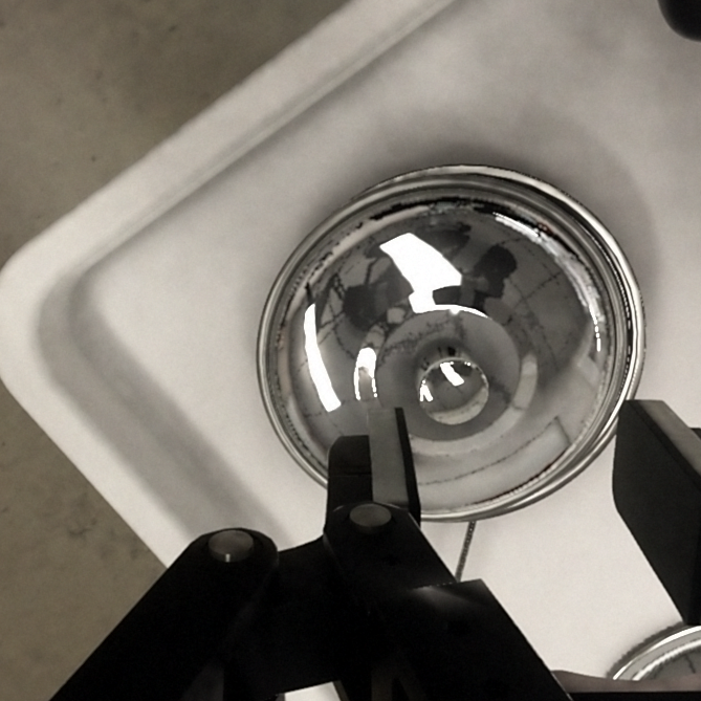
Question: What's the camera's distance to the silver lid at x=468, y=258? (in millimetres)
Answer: roughly 219 mm

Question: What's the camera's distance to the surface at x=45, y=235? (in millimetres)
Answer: roughly 228 mm

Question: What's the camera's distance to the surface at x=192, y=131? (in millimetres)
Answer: roughly 220 mm

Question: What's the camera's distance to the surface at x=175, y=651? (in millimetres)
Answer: roughly 98 mm

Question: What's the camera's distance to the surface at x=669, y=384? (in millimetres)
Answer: roughly 273 mm

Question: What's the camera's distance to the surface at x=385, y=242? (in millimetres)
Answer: roughly 218 mm

